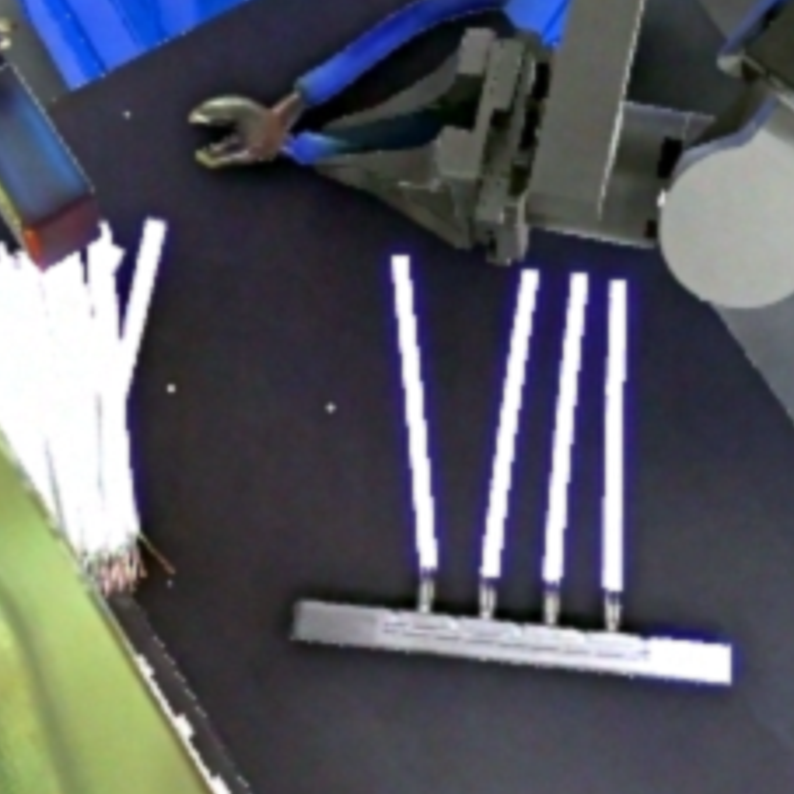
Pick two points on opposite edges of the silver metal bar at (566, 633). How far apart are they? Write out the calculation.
Physical size ≈ 19.2 cm
Edge pixels: (291, 603), (730, 651)
Size in the image = √((730 − 291)² + (651 − 603)²) = 442 px
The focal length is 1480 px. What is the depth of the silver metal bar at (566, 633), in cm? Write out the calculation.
Depth = focal length × physical size ÷ size in the image = 1480 × 19.2 ÷ 442 = 64.3 cm
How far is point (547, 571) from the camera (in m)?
0.650
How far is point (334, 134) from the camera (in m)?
0.675
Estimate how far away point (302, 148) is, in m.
0.676
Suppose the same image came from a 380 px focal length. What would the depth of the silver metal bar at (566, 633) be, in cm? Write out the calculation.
Depth = focal length × physical size ÷ size in the image = 380 × 19.2 ÷ 442 = 16.5 cm
